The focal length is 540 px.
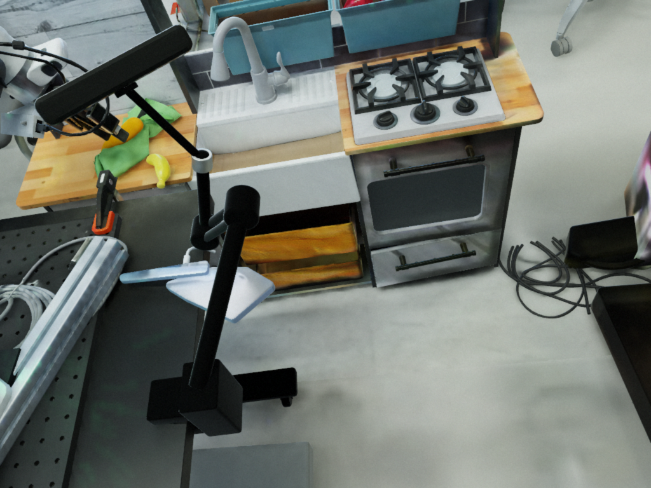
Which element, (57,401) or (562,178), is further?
(562,178)

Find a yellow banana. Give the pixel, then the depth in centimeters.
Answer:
(159, 164), 109.9 centimeters

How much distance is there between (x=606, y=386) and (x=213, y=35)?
1.200 m

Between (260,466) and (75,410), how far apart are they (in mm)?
694

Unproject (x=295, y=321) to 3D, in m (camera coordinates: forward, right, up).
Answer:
(1.519, -0.084, -0.221)

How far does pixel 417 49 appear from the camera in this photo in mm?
1219

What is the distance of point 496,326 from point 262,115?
0.806 metres

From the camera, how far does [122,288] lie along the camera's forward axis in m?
0.762

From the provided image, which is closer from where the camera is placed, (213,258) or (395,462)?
(395,462)

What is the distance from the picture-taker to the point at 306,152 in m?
1.225

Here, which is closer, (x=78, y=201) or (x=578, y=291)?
(x=78, y=201)

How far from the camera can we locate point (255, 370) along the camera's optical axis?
1455 mm

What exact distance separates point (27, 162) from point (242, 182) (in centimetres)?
143.9

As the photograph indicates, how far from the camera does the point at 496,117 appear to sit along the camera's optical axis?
3.431 feet

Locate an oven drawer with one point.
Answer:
[407, 265]

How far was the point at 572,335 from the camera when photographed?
4.469ft

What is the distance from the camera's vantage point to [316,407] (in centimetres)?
136.8

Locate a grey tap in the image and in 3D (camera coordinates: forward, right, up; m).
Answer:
(221, 31), at (1.019, -0.198, 0.405)

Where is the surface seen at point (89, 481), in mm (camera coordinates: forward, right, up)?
(610, -269, -271)

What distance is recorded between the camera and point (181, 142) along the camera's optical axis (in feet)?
2.053
